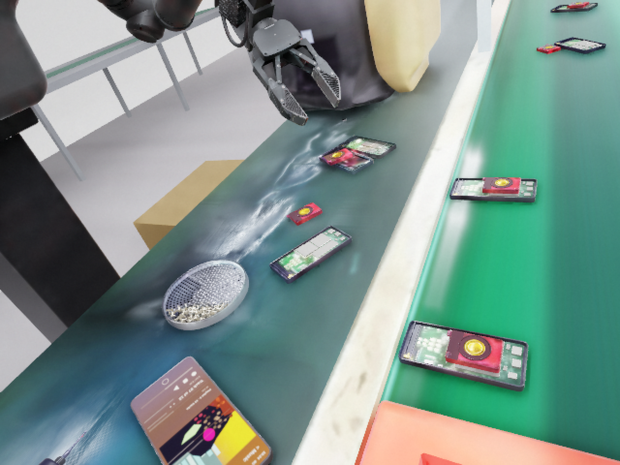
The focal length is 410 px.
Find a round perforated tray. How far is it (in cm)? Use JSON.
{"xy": [222, 279], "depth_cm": 56.0}
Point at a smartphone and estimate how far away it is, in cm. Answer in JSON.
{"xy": [182, 420], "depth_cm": 39.3}
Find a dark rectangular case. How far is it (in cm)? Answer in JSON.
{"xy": [357, 162], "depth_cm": 73.8}
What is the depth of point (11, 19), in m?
0.554
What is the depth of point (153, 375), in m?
0.461
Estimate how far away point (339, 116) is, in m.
0.963
